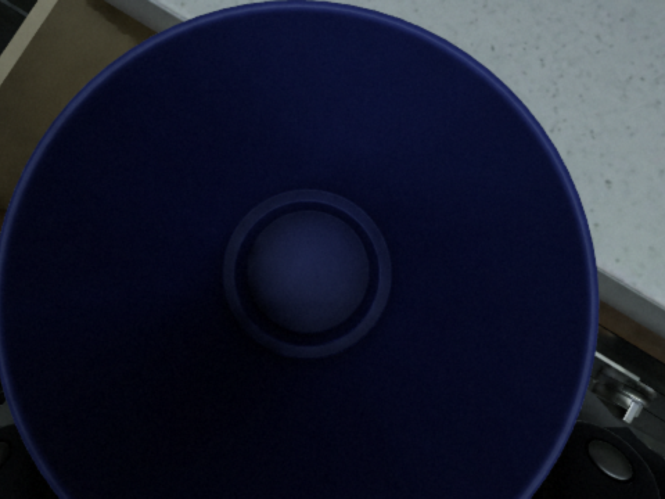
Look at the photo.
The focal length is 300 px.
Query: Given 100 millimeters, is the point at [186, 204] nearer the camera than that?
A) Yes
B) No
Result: A
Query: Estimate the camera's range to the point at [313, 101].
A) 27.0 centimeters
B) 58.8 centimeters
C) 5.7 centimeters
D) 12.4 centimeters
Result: C
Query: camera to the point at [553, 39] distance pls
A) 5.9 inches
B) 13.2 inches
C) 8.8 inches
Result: A
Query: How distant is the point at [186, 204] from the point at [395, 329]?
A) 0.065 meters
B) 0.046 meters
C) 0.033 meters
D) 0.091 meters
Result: A
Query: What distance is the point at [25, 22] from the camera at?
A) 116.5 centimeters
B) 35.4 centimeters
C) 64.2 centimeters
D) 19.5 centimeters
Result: D
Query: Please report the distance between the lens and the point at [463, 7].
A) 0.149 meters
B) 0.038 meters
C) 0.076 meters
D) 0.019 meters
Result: A
